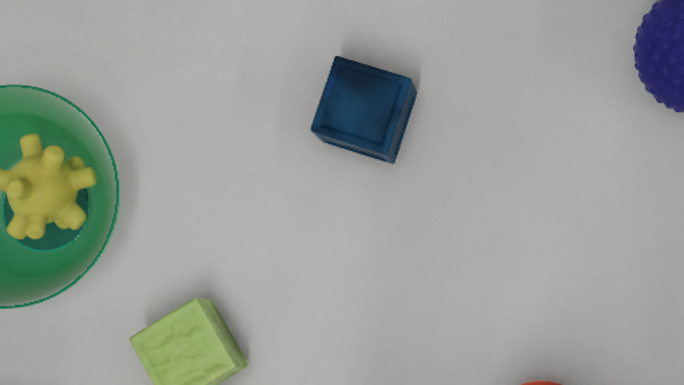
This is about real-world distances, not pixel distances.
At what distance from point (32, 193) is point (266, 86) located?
181 millimetres

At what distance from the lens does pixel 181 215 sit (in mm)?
1180

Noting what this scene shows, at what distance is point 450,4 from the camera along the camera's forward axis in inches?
46.05

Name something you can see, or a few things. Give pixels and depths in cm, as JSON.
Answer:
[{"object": "yellow spiky toy", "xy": [43, 195], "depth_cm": 113.4}, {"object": "dark blue block", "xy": [384, 98], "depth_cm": 111.5}]

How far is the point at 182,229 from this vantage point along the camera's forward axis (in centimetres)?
117.9

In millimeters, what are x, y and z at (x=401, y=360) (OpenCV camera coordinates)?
(41, 116, 1150)

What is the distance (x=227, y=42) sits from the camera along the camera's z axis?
118.8cm

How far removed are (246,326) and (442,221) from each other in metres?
0.156

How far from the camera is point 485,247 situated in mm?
1150

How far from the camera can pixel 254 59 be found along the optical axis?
118.4 centimetres

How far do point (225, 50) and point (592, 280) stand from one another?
0.305 meters

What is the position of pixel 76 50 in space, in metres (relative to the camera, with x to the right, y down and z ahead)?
(-0.191, -0.103, 1.202)

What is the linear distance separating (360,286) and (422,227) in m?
0.060

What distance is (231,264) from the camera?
117.1 centimetres

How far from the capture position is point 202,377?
111.1 cm
